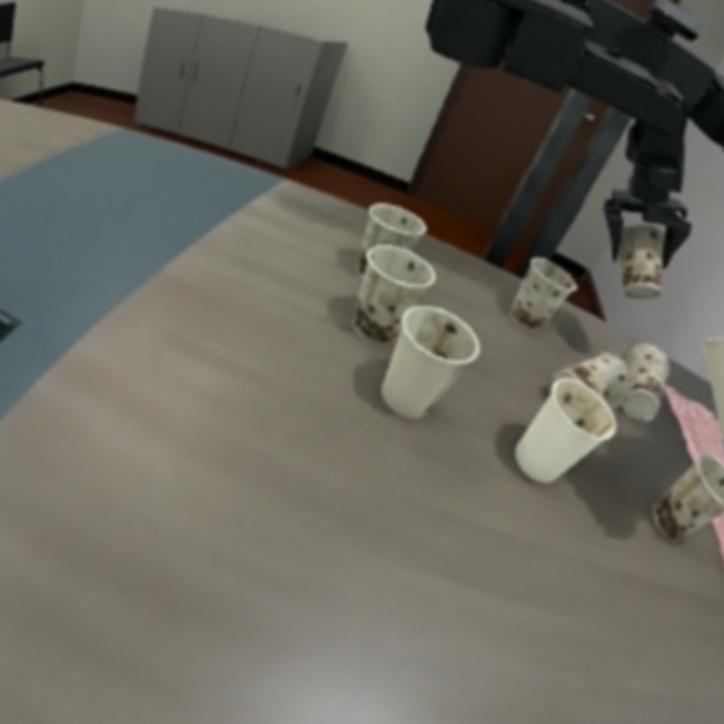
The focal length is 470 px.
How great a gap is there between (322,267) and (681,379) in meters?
0.694

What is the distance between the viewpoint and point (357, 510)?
0.368 m

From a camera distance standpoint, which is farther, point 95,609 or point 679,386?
point 679,386

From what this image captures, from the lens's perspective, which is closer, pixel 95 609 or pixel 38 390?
pixel 95 609

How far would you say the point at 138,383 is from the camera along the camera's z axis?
0.390m

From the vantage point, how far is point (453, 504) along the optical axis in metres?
0.399

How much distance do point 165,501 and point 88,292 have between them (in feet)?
0.887

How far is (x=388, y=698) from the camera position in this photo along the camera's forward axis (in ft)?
0.849

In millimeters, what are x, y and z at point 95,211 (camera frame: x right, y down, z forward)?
(-379, -213, 562)

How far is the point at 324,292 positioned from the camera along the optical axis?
57.5 centimetres

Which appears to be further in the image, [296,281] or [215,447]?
[296,281]

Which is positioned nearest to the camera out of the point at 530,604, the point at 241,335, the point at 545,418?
the point at 530,604

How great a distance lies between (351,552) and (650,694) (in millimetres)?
314

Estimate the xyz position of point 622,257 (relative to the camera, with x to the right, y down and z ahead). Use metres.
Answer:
(0.369, -0.154, 0.582)

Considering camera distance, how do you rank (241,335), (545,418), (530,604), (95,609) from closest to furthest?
(95,609)
(530,604)
(545,418)
(241,335)

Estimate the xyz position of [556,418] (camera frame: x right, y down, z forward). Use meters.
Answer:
(0.180, 0.052, 0.403)

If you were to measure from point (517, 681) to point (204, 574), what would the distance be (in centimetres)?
24.9

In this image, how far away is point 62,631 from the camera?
0.738ft

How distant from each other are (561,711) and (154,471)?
1.235 ft

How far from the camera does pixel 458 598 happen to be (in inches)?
13.03

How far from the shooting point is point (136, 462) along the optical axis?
336 millimetres

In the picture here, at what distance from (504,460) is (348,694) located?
0.930 ft

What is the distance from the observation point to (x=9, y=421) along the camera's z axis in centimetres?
31.6
